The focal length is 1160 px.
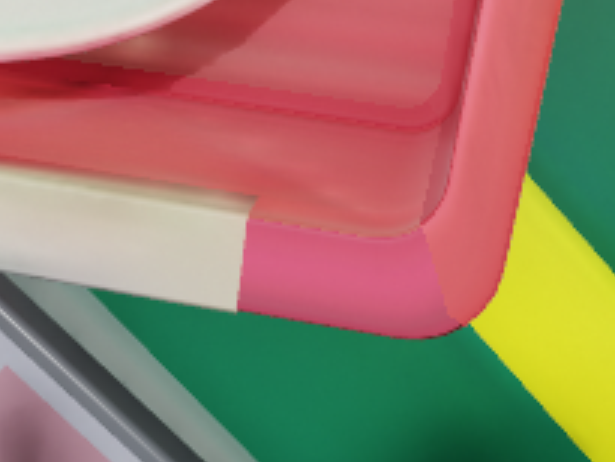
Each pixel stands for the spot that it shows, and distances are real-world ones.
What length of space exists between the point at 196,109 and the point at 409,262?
2.09 inches

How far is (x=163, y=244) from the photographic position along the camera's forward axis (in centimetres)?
11.7

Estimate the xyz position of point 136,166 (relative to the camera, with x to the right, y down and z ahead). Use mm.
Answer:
(-19, -7, 128)

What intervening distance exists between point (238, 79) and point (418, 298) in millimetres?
57

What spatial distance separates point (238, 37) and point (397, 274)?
57 mm

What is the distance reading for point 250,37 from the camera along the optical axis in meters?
0.160

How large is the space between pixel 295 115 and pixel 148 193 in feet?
0.153

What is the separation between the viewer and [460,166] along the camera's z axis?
11.1 centimetres

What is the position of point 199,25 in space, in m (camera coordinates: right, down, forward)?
(-0.015, -0.028, 0.160)

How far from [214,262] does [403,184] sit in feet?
0.089

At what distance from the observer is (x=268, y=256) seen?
116 mm

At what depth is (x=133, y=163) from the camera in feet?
0.422

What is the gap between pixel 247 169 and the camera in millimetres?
132

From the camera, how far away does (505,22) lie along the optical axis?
10.7 cm

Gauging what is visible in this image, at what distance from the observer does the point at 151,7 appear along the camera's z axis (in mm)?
132

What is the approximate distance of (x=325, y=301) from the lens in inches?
4.60

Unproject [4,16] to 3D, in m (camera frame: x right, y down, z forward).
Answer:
(-0.033, -0.023, 0.126)

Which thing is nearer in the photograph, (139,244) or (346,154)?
(139,244)
